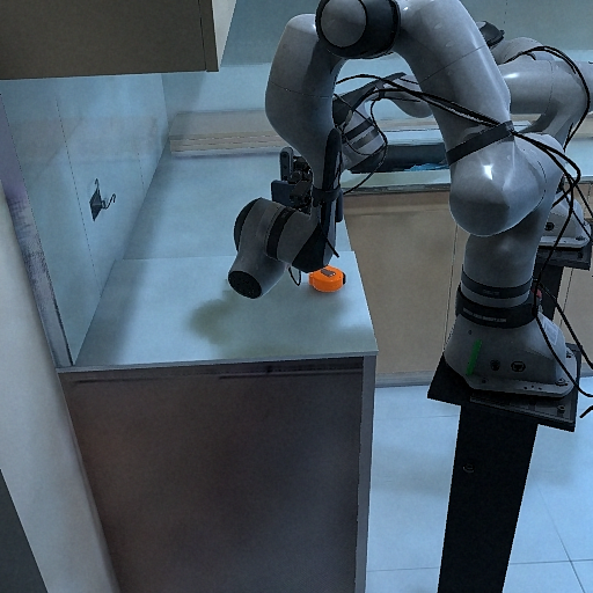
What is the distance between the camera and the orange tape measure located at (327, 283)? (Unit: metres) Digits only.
1.41

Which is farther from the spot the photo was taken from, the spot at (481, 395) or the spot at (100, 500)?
spot at (100, 500)

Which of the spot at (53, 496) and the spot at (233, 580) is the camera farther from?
spot at (233, 580)

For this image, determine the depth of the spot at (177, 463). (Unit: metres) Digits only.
1.39

